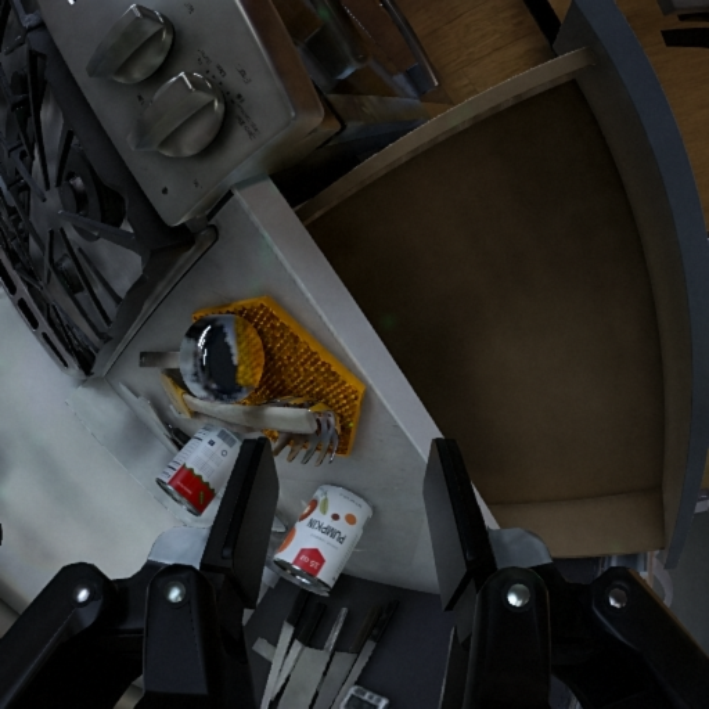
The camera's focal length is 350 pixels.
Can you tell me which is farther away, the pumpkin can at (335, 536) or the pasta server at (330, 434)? The pumpkin can, it's more distant.
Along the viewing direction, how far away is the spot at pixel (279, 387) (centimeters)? Looks like 30.1 cm.
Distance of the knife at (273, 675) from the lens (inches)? It's roughly 20.5 in from the lens.
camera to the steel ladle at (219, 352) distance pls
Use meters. Around 0.227 m.
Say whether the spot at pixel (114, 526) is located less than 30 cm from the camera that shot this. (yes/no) no
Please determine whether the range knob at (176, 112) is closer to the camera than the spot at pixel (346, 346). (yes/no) yes
